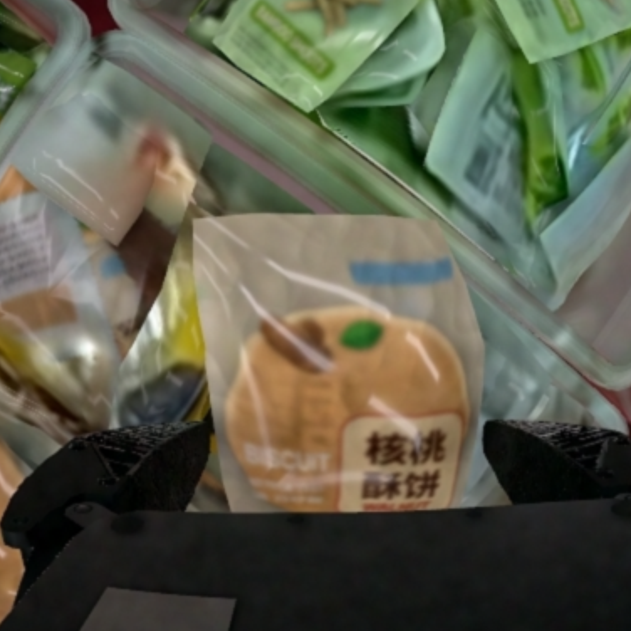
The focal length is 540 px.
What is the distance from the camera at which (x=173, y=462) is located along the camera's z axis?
0.14 meters

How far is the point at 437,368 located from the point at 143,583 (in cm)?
12.9

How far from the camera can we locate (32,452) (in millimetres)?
191

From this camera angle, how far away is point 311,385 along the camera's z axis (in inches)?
6.56

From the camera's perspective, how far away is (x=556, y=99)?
0.737ft

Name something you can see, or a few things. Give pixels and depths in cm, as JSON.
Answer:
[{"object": "walnut biscuit pack", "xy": [376, 388], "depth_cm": 16.5}]

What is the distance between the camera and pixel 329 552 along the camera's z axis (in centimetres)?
5.8

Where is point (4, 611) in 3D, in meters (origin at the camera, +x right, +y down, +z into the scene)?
(-0.129, 0.123, 0.172)

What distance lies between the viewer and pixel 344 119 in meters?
0.21

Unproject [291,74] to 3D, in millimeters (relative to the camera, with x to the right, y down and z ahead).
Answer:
(-10, -97, 202)

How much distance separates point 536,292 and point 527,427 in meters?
0.13

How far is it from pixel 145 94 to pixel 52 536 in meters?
0.15

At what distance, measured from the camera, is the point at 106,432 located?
14.2 centimetres

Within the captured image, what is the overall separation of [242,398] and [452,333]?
71 mm

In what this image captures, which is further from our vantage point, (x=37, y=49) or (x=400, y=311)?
(x=37, y=49)

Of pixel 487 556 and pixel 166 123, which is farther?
pixel 166 123

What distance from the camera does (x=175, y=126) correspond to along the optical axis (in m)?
0.17

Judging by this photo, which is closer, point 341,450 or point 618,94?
point 341,450
